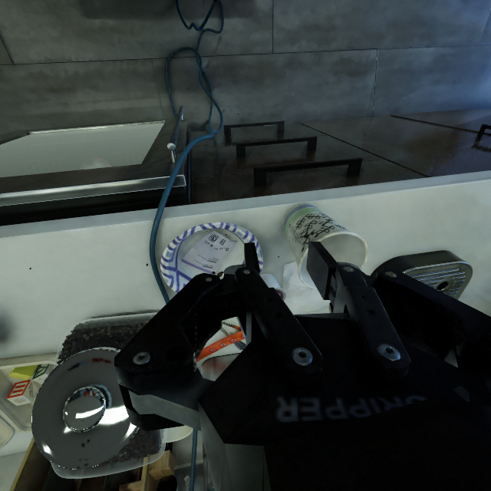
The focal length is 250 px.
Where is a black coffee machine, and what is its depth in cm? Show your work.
Position in the image: (431, 259)
Edge pixels: (375, 268), (456, 255)
Size in pixels = √((456 - 375)² + (268 - 255)²) = 82 px
Physical size ≈ 15.7 cm
Depth = focal length × physical size / size in pixels = 250 × 15.7 / 82 = 47.9 cm
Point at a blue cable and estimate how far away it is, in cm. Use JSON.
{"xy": [190, 146], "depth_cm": 40.4}
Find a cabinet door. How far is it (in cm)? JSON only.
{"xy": [449, 146], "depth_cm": 65.0}
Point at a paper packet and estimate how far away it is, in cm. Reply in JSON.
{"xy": [204, 258], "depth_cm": 40.0}
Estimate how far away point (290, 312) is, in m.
0.09
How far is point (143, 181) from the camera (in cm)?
38.0
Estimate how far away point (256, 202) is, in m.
0.39
